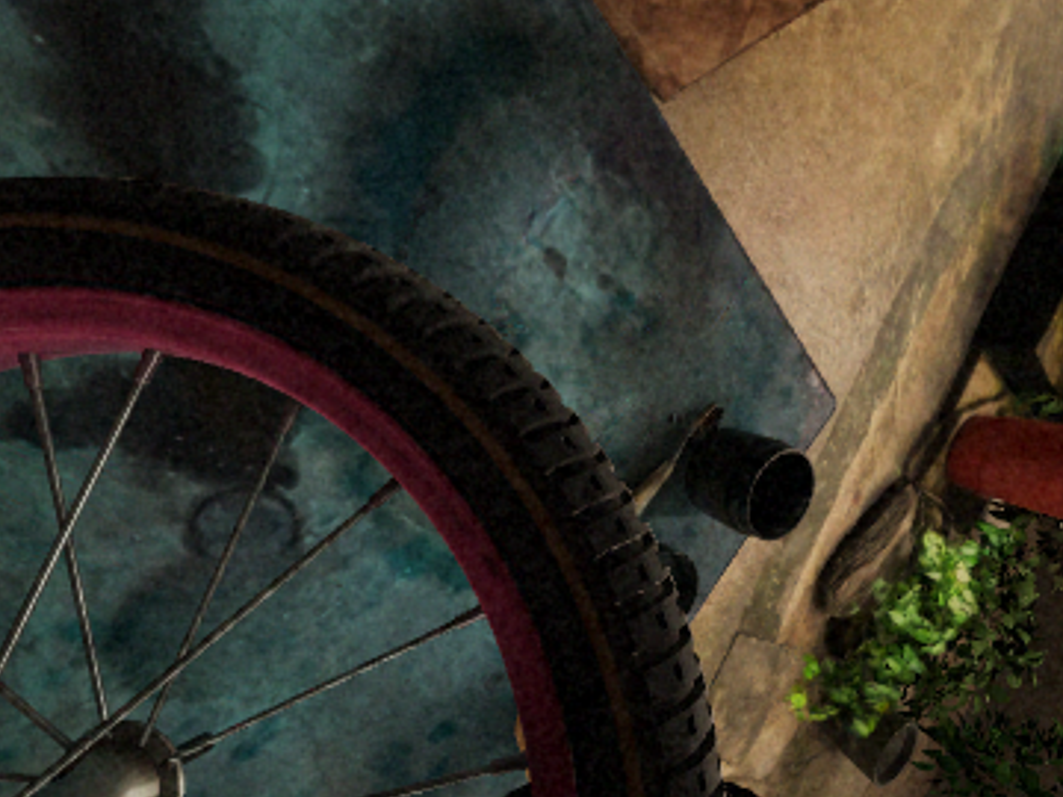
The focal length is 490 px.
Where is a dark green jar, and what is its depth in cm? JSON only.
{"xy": [769, 470], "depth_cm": 45.2}
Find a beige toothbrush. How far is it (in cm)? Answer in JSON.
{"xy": [645, 494], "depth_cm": 41.7}
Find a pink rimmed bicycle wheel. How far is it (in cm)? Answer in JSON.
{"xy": [597, 624], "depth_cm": 12.3}
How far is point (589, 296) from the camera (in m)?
0.357
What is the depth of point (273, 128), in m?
0.245
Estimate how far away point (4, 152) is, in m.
0.205
